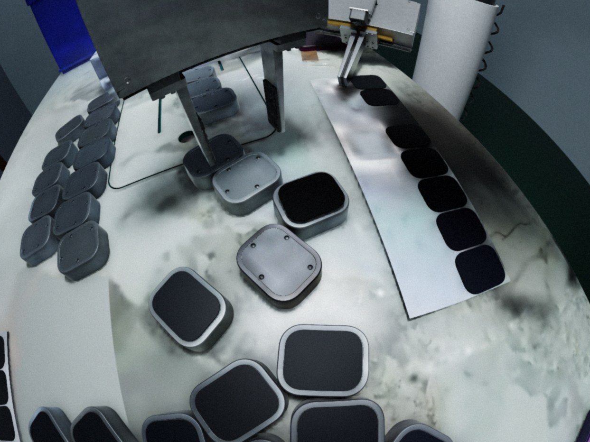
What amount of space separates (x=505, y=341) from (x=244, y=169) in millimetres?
289

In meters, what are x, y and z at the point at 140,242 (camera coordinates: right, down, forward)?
(-0.152, 0.022, 0.245)

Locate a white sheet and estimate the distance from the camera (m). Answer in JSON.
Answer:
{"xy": [392, 214], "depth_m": 0.246}

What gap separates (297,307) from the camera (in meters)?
0.209

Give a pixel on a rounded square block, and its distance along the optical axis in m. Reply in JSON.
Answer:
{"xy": [306, 368], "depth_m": 0.164}

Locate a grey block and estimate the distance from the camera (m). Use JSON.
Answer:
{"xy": [82, 247], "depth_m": 0.221}

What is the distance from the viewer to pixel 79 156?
298mm

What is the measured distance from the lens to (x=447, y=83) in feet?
1.705

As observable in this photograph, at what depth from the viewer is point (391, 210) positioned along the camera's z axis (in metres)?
0.248

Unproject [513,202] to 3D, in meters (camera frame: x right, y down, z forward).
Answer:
(0.252, -0.021, 0.251)

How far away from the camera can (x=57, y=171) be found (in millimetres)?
288

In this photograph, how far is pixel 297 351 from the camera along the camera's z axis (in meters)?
0.171

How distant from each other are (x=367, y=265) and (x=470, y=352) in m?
0.117

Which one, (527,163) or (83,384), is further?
(527,163)

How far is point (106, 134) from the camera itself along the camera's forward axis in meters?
0.320

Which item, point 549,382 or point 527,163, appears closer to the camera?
point 549,382

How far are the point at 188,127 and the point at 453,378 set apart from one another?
0.398 metres

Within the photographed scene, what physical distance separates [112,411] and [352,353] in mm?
198

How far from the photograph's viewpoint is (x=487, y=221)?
240mm

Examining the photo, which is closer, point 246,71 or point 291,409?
point 291,409
